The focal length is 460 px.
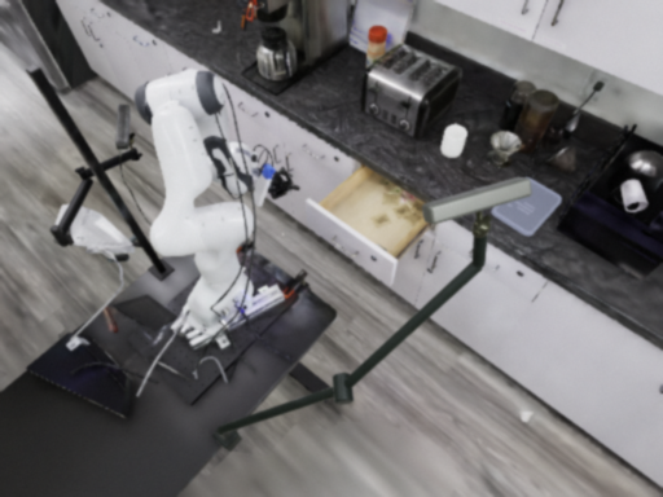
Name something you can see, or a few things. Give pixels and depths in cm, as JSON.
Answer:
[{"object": "base door", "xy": [83, 25], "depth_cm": 269.0}, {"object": "tall brown container", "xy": [536, 105], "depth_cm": 149.8}, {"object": "drawer", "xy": [339, 216], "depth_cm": 171.1}, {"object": "black dish rack", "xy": [582, 227], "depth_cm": 137.7}]

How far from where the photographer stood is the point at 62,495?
1180 millimetres

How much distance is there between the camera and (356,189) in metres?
1.784

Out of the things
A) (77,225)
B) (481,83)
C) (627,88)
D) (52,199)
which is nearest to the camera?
(77,225)

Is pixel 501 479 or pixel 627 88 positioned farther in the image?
pixel 501 479

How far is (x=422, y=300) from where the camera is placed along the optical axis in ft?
6.845

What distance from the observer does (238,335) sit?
1.395 metres

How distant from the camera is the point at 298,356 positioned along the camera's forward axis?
4.503 feet

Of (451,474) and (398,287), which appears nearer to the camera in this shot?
(451,474)

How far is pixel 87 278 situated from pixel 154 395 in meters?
1.373

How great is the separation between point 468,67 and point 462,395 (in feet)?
4.596

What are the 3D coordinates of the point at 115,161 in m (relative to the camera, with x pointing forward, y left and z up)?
(1.410, 0.665, 0.270)

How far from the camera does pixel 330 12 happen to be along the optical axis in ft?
5.986

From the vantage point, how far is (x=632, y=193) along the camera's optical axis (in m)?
1.309

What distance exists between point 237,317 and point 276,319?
124 millimetres

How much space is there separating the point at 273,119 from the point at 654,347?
157.5cm

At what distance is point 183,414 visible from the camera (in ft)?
4.216

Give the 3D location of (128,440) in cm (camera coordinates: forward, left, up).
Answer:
(125.0, 55.4, -52.6)
